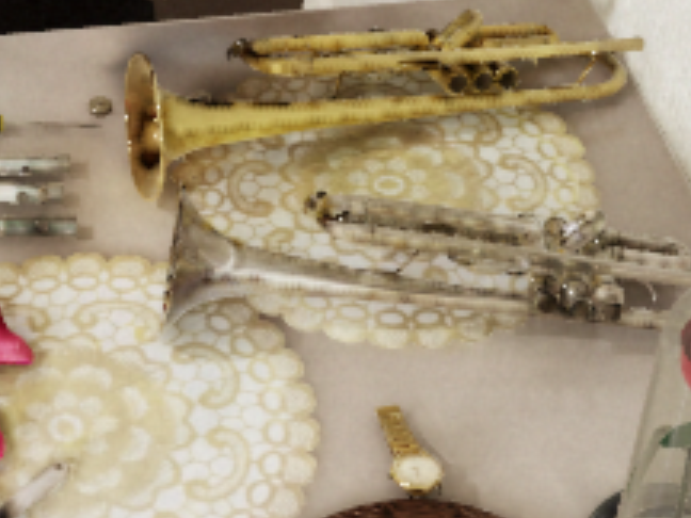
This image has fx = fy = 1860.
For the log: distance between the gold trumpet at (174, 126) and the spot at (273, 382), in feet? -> roughly 0.8 ft
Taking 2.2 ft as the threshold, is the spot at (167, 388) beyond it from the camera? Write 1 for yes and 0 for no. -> 1
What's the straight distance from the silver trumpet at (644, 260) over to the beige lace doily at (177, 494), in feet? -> I get 1.4 ft.
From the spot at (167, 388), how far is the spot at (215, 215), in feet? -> Close to 0.6 ft.
